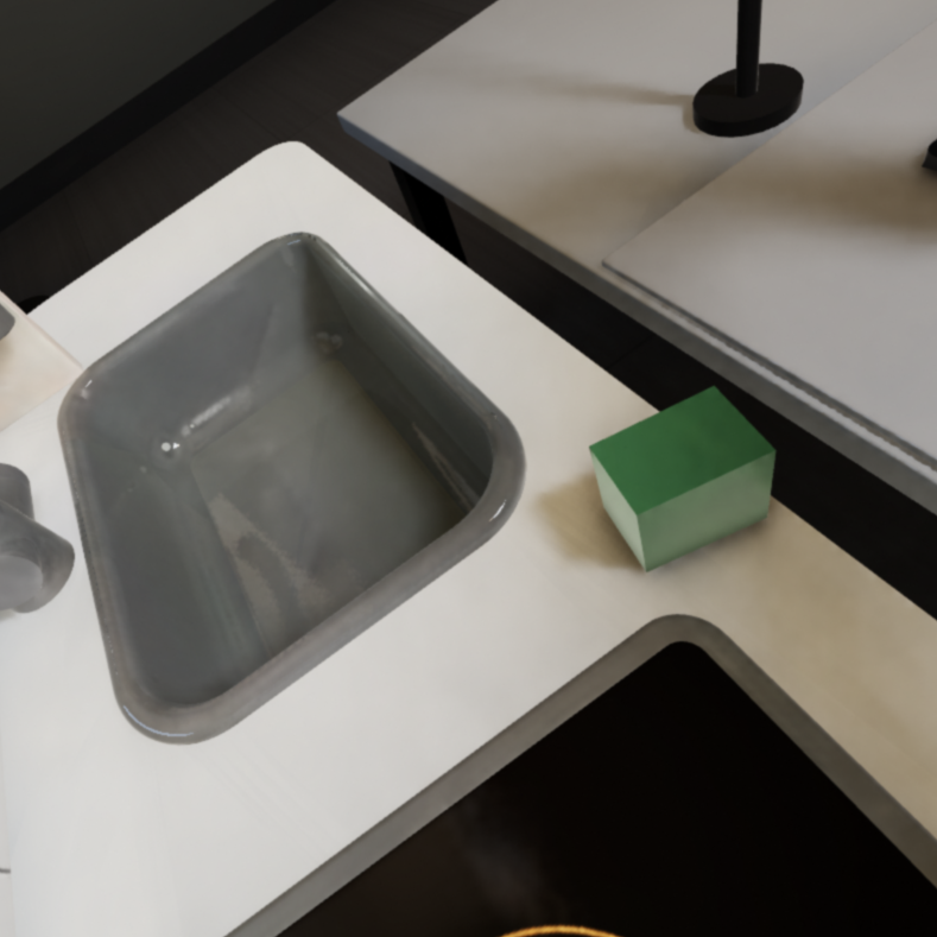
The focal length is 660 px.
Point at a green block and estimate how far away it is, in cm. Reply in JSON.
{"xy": [649, 469], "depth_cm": 18.0}
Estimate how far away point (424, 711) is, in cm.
20.2
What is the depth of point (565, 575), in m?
0.21
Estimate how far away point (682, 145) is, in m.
0.49
